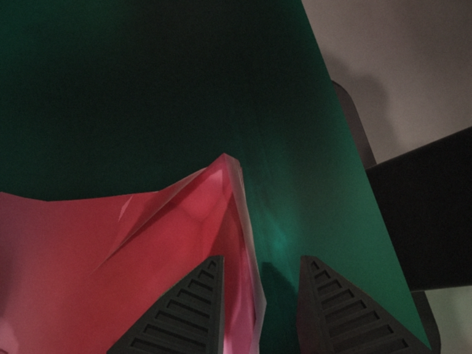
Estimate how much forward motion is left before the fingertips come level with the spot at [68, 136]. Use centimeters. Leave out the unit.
6.6
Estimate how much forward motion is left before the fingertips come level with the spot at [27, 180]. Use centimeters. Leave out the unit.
4.6
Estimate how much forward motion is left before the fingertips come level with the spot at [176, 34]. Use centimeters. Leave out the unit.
12.7
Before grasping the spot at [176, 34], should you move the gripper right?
no
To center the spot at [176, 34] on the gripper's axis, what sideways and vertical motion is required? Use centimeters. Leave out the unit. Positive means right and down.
[-3.7, -5.3]
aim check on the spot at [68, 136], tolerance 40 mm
no
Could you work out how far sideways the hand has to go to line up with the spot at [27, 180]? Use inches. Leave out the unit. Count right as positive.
-3.4
